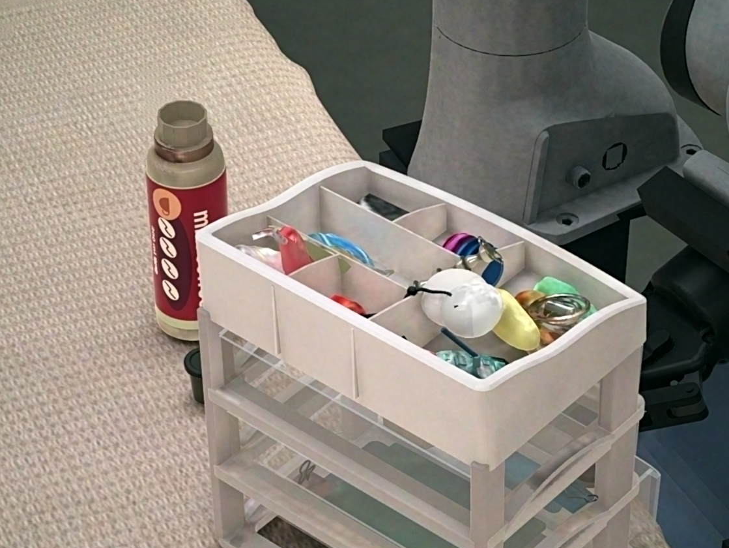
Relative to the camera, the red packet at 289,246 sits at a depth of 4.6ft.
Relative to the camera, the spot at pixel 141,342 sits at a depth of 5.7ft.
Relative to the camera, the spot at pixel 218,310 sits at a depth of 4.7ft.
